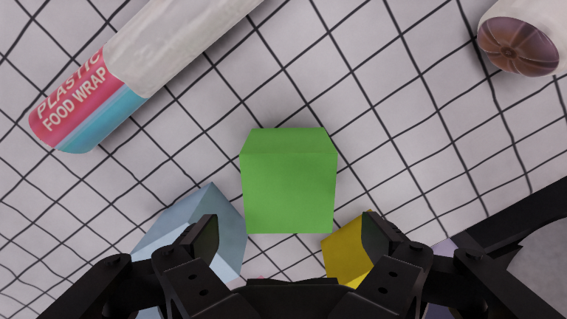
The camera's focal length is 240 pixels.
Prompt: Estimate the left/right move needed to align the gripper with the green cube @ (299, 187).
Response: right 0.8 centimeters

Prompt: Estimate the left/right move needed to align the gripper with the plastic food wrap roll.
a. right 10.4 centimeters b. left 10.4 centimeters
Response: b

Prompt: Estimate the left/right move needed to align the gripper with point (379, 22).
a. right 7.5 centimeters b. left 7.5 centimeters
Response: a

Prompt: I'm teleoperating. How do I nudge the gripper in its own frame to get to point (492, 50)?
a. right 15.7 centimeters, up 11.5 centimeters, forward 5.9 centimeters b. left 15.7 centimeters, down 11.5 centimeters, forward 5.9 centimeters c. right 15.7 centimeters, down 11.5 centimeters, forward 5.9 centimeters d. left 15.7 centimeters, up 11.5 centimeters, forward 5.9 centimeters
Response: a

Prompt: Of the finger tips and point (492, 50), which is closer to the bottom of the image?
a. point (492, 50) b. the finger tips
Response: b

